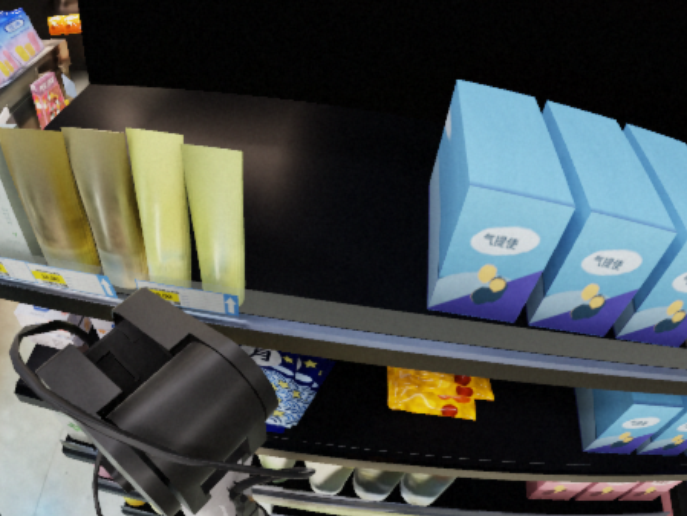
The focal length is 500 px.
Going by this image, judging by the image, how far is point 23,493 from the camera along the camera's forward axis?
146.5 centimetres

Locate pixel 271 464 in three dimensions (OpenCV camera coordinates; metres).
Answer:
(-0.119, 0.334, 0.764)

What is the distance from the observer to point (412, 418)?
2.268ft

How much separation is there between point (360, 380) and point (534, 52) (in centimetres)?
54.2

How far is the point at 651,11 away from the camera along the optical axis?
558 mm

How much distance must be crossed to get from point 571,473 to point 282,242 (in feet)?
1.70

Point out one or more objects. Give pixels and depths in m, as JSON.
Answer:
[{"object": "pale yellow container", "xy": [161, 241], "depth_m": 0.409}]

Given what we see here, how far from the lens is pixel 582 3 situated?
22.67 inches

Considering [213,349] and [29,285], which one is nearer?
[213,349]

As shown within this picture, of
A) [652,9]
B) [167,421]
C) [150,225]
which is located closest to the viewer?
[167,421]

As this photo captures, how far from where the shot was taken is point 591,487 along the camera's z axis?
774 mm

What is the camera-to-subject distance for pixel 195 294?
424 millimetres

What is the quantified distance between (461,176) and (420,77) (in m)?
0.34

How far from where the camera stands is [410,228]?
0.56 meters

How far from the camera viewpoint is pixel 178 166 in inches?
14.57

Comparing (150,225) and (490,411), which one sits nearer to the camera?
(150,225)

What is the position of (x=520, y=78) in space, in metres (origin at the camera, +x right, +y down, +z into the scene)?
(0.257, -0.263, 0.673)

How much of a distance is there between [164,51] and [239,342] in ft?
1.64
